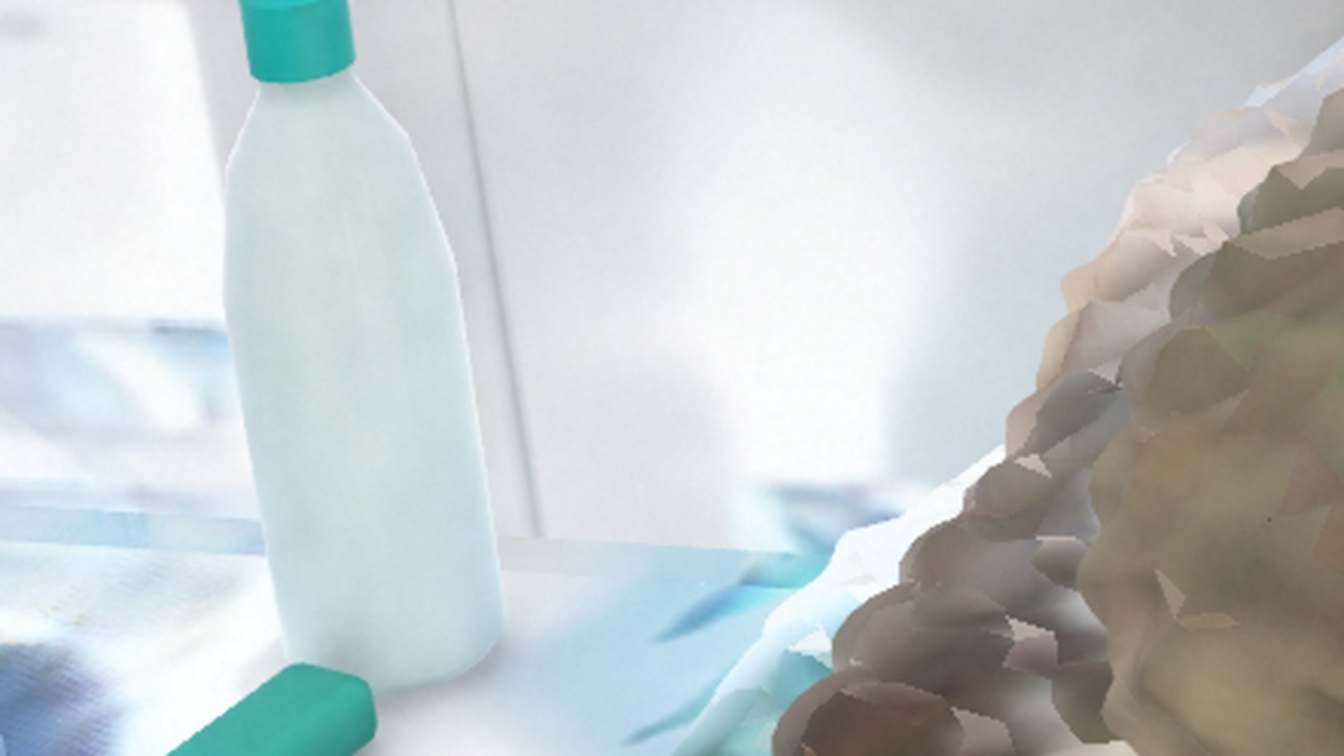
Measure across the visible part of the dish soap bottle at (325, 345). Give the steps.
Physical size ≈ 6.1 cm
Edge pixels: (232, 360), (462, 325)
Size in the image = √((462 − 232)² + (360 − 325)²) = 233 px
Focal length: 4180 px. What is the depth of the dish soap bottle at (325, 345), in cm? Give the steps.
Depth = focal length × physical size / size in the image = 4180 × 6.1 / 233 = 109.4 cm
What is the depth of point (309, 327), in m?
1.069
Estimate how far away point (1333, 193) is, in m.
0.669
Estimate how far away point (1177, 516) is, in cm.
59.2
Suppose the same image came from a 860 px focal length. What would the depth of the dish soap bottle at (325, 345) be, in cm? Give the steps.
Depth = focal length × physical size / size in the image = 860 × 6.1 / 233 = 22.5 cm
